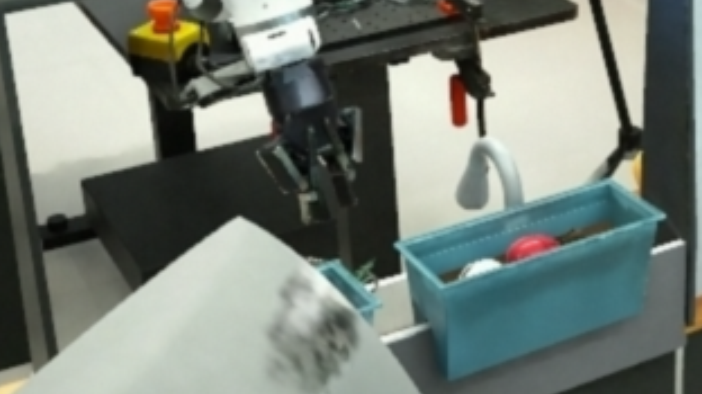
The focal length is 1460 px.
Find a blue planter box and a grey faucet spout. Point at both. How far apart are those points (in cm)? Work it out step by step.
Blue planter box: at (482, 305), depth ≈ 141.0 cm
Grey faucet spout: at (466, 197), depth ≈ 161.0 cm
Gap across the image ≈ 8.1 cm
Depth gap = 161.0 - 141.0 = 20.0 cm
Distance = √(gap across the image² + depth gap²) = √(8.1² + 20.0²) = 21.6 cm
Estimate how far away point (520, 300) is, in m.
1.435
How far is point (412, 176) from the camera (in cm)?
325.7
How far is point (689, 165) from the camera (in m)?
1.538
